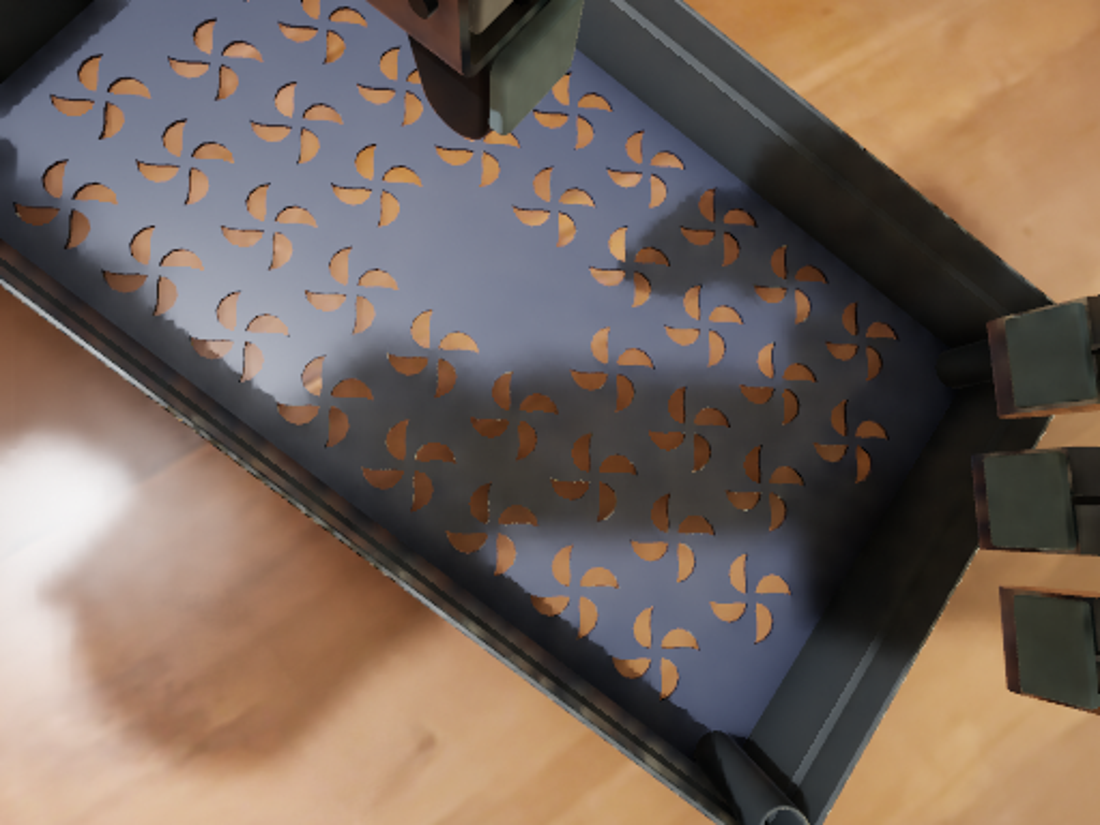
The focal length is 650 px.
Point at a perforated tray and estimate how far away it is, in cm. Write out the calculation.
Location: (772, 757)
Endpoints: (324, 528), (706, 20)
Size in the image = sqrt((706 - 324)**2 + (528 - 20)**2) = 636 px
True size ~ 20.4 cm
Distance from the camera = focal length * true size / size in the image = 650 * 20.4 / 636 = 20.8 cm
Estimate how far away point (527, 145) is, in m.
0.24
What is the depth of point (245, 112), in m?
0.23
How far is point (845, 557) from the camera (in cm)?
24.1
